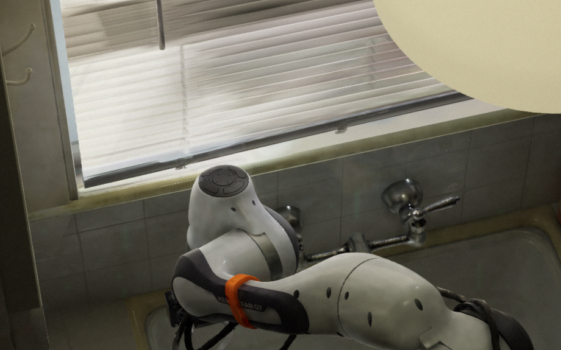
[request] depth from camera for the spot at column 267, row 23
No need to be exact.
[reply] 2.7 meters.
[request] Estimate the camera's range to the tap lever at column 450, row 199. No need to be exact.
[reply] 3.0 meters.
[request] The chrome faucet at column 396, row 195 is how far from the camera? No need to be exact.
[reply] 3.1 meters.
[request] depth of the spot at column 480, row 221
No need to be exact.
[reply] 3.2 meters.
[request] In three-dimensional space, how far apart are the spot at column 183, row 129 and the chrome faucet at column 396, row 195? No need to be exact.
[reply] 0.4 meters.
